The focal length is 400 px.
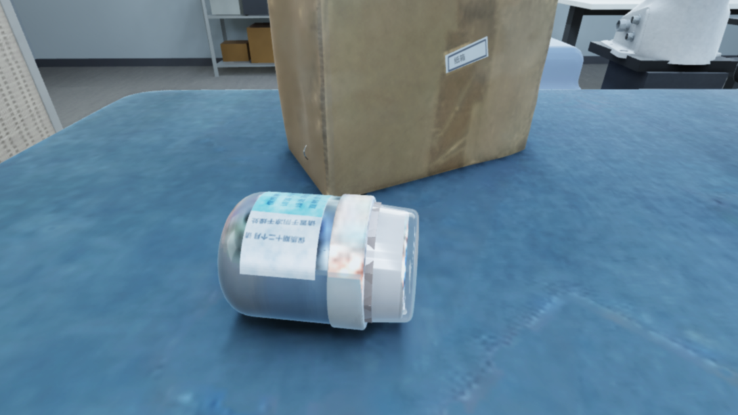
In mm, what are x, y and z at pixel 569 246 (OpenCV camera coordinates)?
(139, 27, 279)

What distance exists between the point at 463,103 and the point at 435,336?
21.1 centimetres

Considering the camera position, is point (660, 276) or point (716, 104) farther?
point (716, 104)

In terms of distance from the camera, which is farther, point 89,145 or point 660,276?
point 89,145

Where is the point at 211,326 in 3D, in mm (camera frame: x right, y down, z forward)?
(-86, 64, 215)

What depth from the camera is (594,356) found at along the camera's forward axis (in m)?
0.201

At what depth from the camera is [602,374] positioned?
192 millimetres

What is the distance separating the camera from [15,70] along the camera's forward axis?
928 mm

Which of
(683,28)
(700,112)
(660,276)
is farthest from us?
(683,28)

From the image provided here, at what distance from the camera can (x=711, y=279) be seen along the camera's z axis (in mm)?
252

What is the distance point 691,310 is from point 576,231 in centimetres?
8.4

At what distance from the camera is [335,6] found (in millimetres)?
252

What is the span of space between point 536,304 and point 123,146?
42.9 cm

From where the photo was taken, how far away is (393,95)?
305 millimetres

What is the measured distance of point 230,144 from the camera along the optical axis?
1.419ft

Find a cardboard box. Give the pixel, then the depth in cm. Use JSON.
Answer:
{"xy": [374, 109], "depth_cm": 30.2}

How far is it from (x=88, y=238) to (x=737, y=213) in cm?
49.3

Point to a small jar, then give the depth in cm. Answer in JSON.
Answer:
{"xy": [278, 280], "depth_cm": 17.9}

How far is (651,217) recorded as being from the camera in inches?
12.27
